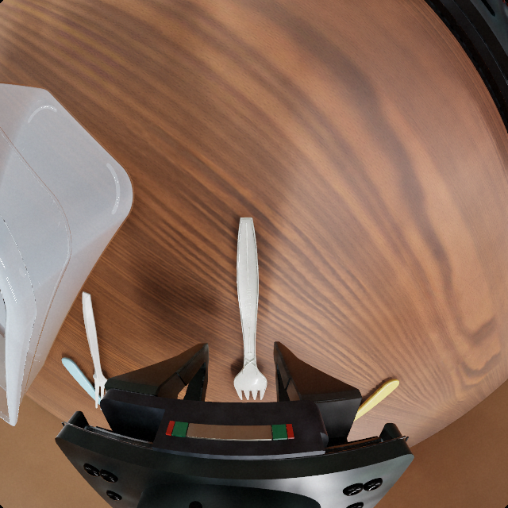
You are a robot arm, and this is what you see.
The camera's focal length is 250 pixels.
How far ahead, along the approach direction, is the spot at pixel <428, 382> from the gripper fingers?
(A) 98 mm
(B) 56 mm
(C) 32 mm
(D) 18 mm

(B) 56 mm

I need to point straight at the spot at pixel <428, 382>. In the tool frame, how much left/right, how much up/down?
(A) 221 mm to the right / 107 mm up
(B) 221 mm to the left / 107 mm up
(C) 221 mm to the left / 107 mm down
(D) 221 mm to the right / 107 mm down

(D) 221 mm to the right / 107 mm down

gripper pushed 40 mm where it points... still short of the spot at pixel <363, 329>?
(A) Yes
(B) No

(B) No

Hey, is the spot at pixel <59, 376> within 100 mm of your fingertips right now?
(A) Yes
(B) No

(B) No

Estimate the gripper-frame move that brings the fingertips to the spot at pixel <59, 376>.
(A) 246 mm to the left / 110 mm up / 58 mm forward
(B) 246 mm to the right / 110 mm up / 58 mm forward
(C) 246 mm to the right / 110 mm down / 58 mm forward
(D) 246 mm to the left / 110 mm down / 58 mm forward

(D) 246 mm to the left / 110 mm down / 58 mm forward

